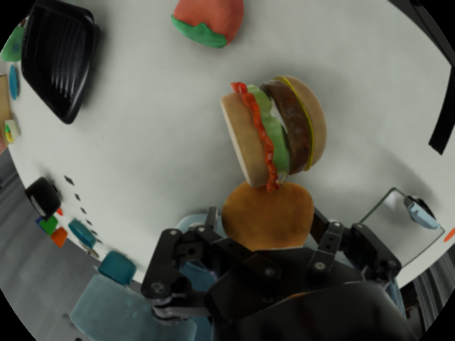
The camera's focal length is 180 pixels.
the black ridged tray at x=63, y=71 left/right from fingers:
11 inches left
required lateral move for pixel x=303, y=174:
Right
hand move to pixel x=106, y=96:
7 inches left / 5 inches up / 1 inch forward
pixel x=78, y=187 fingertip range:
15 inches
camera depth of the black ridged tray:
6 inches
in-hand camera vertical offset from the gripper's centerline to the black ridged tray:
7 inches up
